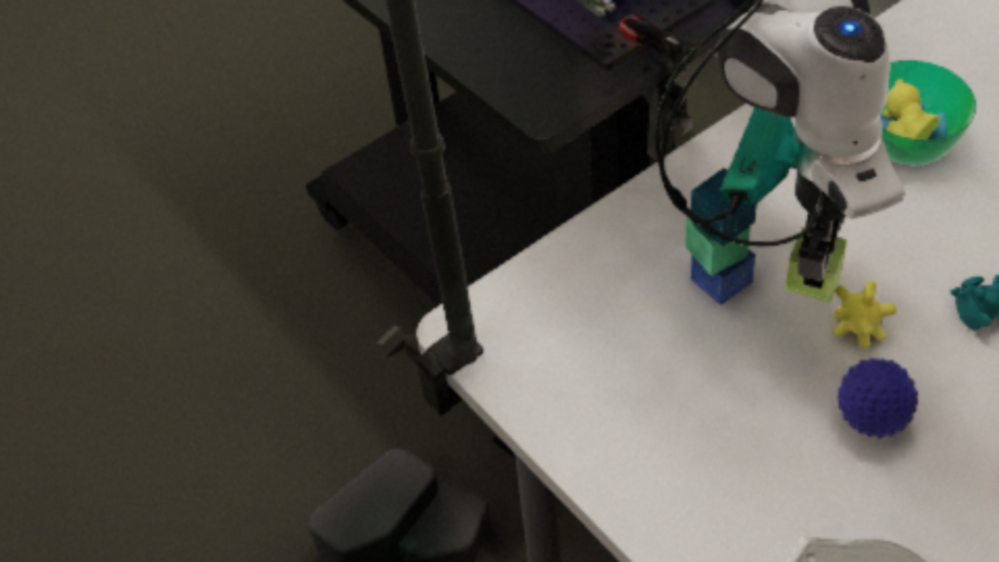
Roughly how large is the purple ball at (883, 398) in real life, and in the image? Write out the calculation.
Actual size ~ 8.4 cm
Opposite edges: (837, 398), (917, 398)
Size in the image = 917 - 837 = 80 px
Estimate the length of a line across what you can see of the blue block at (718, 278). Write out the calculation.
Actual size ~ 7.4 cm
Opposite edges: (692, 280), (753, 276)
Size in the image = sqrt((753 - 692)**2 + (280 - 276)**2) = 61 px
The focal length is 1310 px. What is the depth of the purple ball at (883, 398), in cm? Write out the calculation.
Depth = focal length * actual size / size in the image = 1310 * 8.4 / 80 = 137.6 cm
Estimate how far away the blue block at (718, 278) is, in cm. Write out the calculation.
Depth = focal length * actual size / size in the image = 1310 * 7.4 / 61 = 158.9 cm
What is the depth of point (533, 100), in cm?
165.5
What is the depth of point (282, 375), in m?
2.37
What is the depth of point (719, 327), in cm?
153.3
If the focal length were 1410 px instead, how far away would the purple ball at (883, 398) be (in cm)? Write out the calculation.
Depth = focal length * actual size / size in the image = 1410 * 8.4 / 80 = 148.1 cm
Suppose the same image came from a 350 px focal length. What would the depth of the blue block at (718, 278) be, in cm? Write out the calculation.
Depth = focal length * actual size / size in the image = 350 * 7.4 / 61 = 42.5 cm
